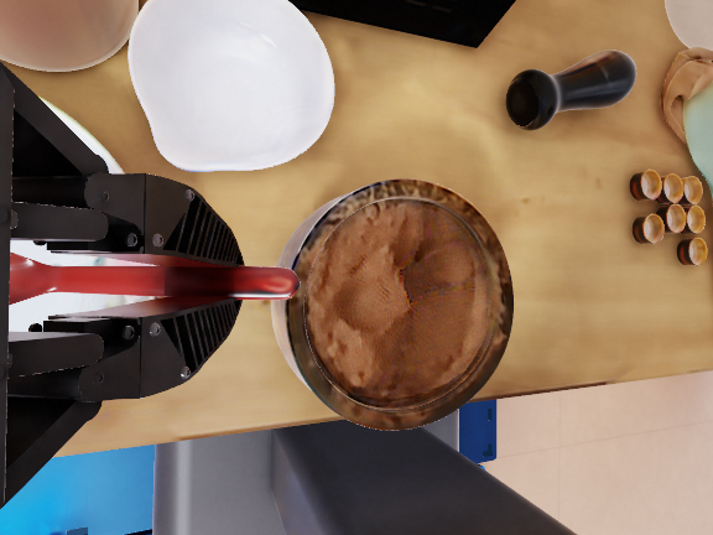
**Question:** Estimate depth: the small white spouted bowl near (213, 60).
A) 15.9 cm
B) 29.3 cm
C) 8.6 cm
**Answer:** B) 29.3 cm

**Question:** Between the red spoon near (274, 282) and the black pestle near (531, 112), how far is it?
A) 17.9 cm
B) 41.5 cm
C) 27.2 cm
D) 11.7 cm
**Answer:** C) 27.2 cm

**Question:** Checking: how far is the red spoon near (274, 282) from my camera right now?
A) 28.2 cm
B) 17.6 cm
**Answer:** B) 17.6 cm

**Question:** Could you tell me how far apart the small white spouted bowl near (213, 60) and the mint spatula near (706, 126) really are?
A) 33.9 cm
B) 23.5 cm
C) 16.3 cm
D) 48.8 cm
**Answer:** D) 48.8 cm

